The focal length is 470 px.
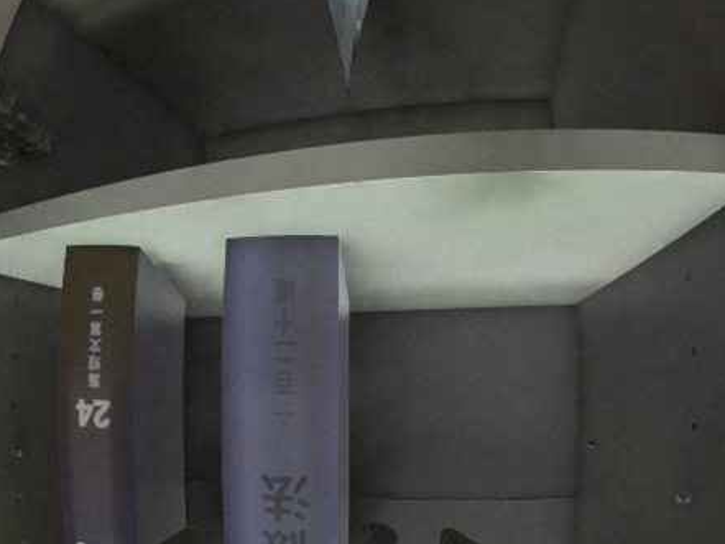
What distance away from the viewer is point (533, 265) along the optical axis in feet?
0.768

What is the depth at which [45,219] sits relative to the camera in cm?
15.9

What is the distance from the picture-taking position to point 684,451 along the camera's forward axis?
0.527ft

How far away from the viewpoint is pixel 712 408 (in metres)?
0.141

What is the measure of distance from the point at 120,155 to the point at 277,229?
25.7 cm

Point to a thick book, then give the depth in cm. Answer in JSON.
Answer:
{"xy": [301, 387], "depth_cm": 17.0}

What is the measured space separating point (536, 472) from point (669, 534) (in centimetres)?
20.0

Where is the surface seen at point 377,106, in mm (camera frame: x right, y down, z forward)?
(15, -161, 441)

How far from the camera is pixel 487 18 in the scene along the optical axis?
0.312 meters

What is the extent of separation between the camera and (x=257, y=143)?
0.467 meters

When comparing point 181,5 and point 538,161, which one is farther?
point 181,5

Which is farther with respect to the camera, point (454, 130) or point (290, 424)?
point (454, 130)

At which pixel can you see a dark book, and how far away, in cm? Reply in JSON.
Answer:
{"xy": [109, 324], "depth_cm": 17.7}

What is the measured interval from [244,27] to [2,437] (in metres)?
0.329

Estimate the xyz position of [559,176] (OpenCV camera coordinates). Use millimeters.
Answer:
(56, -27, 124)

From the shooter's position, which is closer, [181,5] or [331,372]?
[331,372]

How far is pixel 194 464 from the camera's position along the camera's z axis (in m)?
0.416

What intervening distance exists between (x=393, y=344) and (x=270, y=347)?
23.9cm

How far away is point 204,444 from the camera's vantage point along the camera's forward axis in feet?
1.371
